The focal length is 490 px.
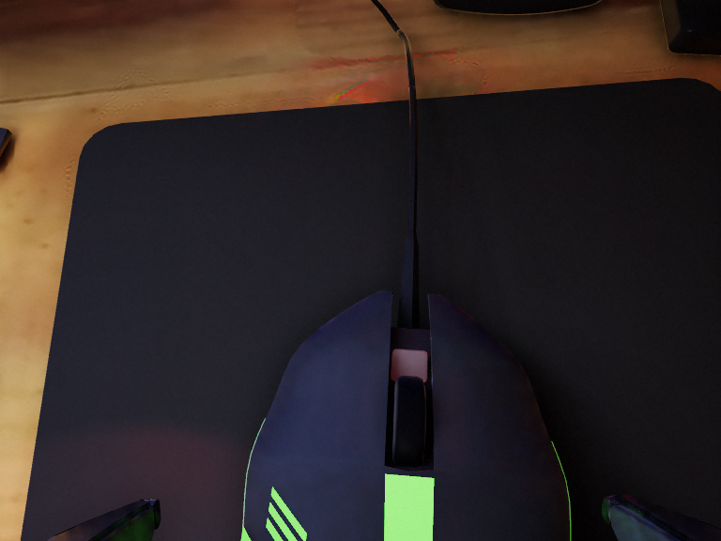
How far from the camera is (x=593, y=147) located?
0.16 metres

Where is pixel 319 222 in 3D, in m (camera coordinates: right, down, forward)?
(-0.012, -0.015, 0.149)

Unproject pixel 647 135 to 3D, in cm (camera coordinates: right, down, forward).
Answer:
(9.2, -4.3, 15.8)

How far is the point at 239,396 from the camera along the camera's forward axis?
5.12 inches

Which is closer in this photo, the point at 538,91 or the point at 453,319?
the point at 453,319

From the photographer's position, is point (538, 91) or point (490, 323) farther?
point (538, 91)

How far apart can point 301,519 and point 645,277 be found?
0.373 feet

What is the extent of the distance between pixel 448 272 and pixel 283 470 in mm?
73

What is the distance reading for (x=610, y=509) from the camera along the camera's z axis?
8.8cm

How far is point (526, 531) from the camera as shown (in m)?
0.09

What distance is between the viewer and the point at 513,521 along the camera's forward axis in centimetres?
8.7

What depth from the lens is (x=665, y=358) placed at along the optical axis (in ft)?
0.43

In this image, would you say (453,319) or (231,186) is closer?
(453,319)

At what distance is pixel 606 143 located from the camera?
15.7 centimetres

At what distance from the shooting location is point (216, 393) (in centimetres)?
13.1

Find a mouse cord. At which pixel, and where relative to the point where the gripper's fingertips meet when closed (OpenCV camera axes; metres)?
[411,275], offset (0.009, -0.042, 0.036)

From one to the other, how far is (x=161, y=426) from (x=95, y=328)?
0.115 feet
